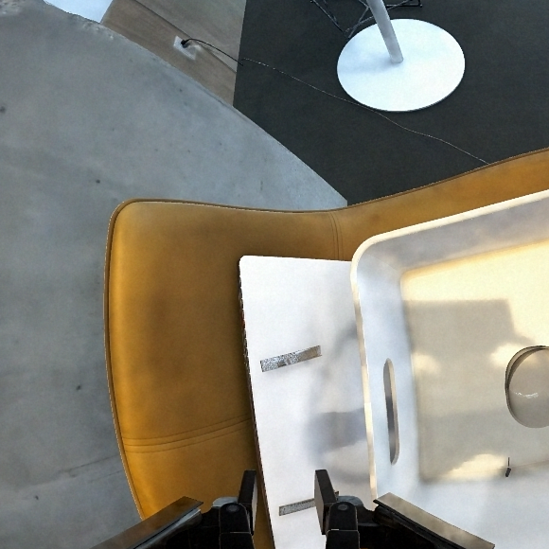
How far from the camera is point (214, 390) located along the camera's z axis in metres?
0.21

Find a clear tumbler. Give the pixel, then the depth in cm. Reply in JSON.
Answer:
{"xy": [538, 398], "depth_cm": 20.5}

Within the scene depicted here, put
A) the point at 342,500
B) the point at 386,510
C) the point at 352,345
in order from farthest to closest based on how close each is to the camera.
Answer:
1. the point at 352,345
2. the point at 342,500
3. the point at 386,510

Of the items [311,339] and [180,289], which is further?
[311,339]

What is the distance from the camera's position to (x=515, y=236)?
215 mm

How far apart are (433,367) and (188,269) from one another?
284 mm

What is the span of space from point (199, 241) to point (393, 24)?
153.7 centimetres

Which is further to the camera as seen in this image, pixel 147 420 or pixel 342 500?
pixel 147 420

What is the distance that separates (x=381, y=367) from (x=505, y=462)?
23.6 cm

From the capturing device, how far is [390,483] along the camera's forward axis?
0.20 metres

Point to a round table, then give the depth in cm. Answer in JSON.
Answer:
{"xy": [376, 79], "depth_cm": 103.8}

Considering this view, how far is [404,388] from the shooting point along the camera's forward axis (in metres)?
0.27

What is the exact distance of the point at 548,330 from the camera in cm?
22.3

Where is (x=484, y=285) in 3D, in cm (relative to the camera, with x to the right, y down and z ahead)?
(23.4, 1.2, 27.4)

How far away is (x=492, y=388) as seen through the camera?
0.834 feet

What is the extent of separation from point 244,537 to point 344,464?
0.20 meters

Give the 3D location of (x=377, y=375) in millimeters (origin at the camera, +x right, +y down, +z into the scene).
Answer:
(79, 78, 212)

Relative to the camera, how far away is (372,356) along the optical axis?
0.21 meters

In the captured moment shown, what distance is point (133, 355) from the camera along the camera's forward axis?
0.18m
